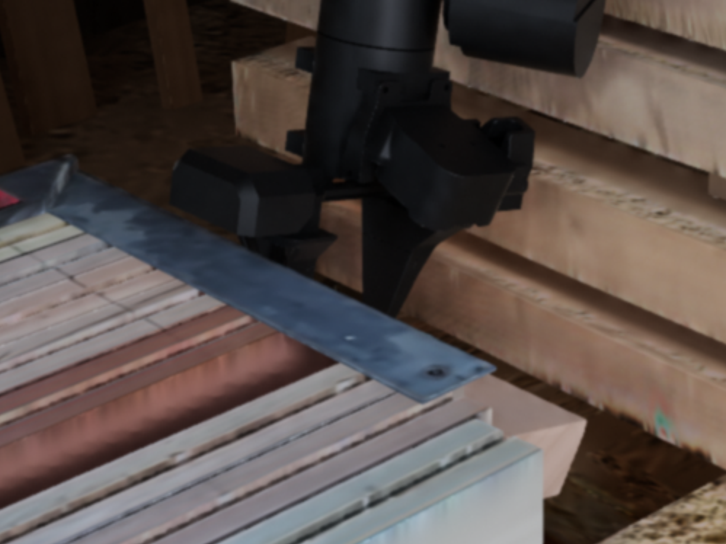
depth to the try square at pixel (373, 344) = 79.4 centimeters.
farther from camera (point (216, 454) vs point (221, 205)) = Point (221, 205).
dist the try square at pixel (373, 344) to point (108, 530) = 16.6 centimeters.
